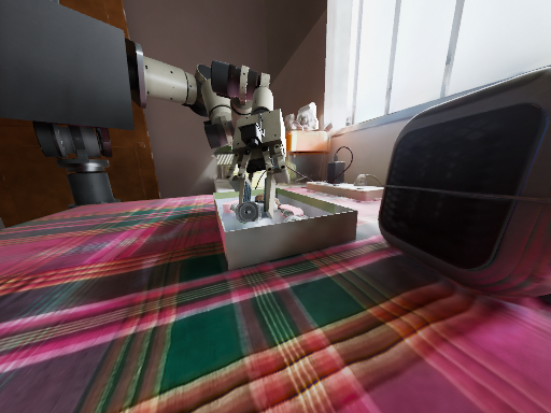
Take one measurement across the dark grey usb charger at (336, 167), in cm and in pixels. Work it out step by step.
Physical size ≈ 9.9 cm
Edges: (336, 152), (336, 183)
Apparent size = 183 - 152 = 31 px
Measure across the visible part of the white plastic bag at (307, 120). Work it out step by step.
Physical size ≈ 9.4 cm
Edges: (305, 106), (309, 131)
Apparent size = √((309 - 305)² + (131 - 106)²) = 25 px
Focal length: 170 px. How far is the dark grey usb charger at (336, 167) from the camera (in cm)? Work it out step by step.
Distance = focal length · physical size / apparent size = 170 · 9.9 / 31 = 54.3 cm
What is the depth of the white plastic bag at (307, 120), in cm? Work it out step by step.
Distance = focal length · physical size / apparent size = 170 · 9.4 / 25 = 63.9 cm
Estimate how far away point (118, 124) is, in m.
0.56
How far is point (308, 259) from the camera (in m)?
0.17
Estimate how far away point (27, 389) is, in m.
0.07
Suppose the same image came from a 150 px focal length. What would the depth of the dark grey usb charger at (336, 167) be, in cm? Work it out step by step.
Distance = focal length · physical size / apparent size = 150 · 9.9 / 31 = 47.9 cm
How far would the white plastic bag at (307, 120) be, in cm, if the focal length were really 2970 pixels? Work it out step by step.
Distance = focal length · physical size / apparent size = 2970 · 9.4 / 25 = 1116.7 cm
